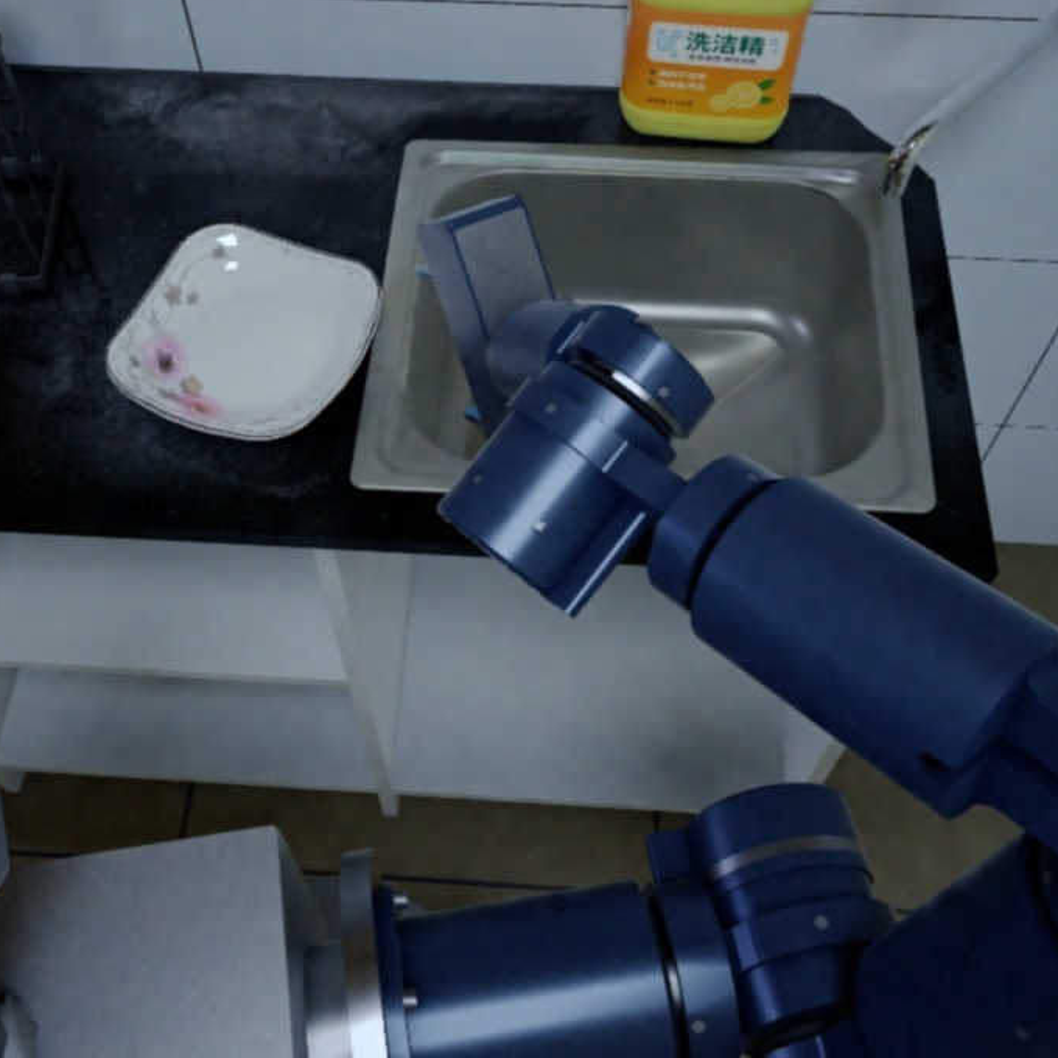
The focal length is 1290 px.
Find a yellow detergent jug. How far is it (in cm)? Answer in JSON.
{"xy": [696, 2], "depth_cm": 101.2}
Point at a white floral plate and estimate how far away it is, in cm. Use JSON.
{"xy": [248, 347], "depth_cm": 101.6}
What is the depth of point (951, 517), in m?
0.943
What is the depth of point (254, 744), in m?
1.582
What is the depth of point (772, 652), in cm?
43.7
